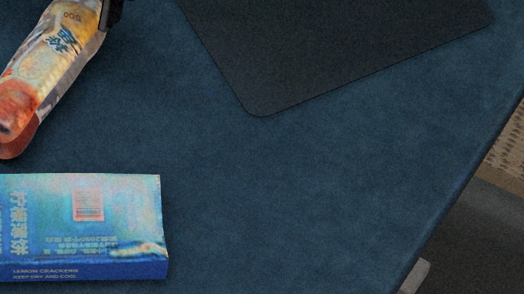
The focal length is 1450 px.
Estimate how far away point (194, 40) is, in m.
1.479
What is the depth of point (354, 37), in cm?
149.7
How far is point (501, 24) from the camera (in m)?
1.528
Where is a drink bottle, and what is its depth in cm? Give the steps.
Pixel: (23, 99)
Endpoints: (16, 52), (67, 89)
Span in pixels = √((67 - 16)² + (89 - 52)²) = 63 px
Actual span ≈ 6.0 cm
Depth = focal length × actual span / span in pixels = 1450 × 6.0 / 63 = 138.1 cm
